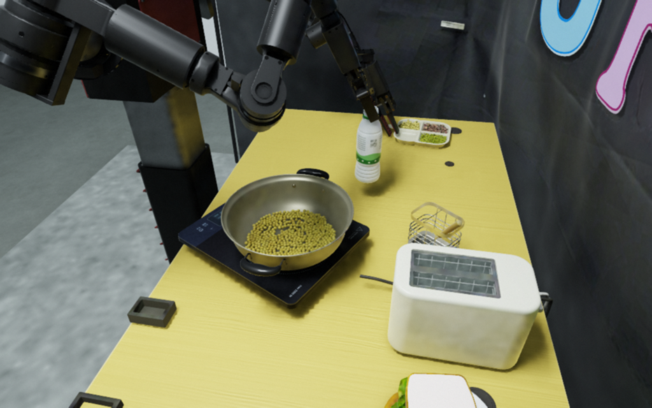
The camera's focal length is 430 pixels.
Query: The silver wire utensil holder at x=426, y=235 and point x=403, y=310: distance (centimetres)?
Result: My estimate is 35 centimetres.
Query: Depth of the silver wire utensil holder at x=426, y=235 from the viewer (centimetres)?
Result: About 100 centimetres.
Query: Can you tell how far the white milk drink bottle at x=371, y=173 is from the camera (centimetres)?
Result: The white milk drink bottle at x=371, y=173 sits about 106 centimetres away.
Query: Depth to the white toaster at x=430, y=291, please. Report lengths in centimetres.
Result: About 66 centimetres from the camera.
